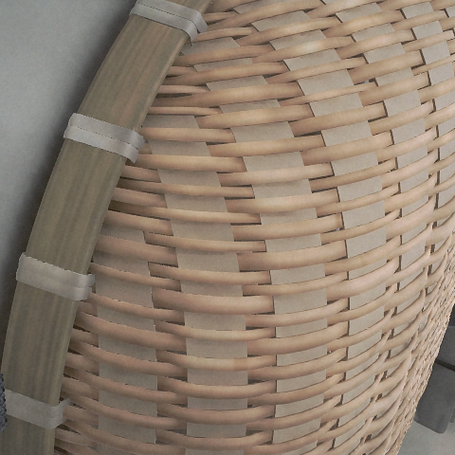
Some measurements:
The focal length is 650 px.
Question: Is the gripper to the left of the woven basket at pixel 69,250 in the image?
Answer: No

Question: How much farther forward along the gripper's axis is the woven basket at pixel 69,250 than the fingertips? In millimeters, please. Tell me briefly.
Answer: 37 millimeters.

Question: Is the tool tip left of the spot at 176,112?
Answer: No

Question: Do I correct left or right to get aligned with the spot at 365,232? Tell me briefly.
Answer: The spot at 365,232? right.

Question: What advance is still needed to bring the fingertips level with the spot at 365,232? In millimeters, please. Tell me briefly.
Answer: The spot at 365,232: 51 millimeters.

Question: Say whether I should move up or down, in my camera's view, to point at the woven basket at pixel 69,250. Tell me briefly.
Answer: Up, in the image.

